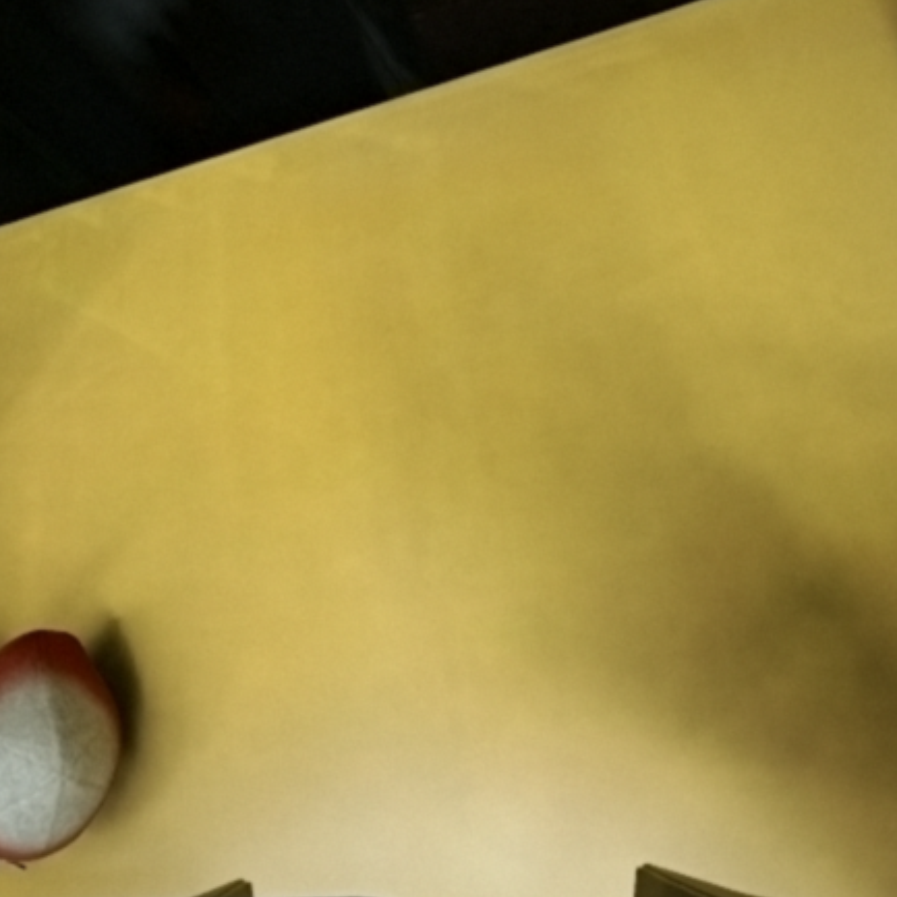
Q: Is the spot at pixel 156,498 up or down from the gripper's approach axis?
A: Down.
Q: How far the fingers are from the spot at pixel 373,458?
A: Roughly 23.9 cm.
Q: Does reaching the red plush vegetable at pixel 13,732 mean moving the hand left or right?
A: Left.
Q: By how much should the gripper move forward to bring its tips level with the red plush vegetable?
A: Roughly 14.4 cm.
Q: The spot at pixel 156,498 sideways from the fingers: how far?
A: 14.6 cm to the left.
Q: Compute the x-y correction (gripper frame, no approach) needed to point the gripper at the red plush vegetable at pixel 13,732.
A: 16.8 cm to the left; 8.1 cm down.
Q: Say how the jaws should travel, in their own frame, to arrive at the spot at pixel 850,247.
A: 18.8 cm to the right; 10.1 cm up; 22.7 cm forward.
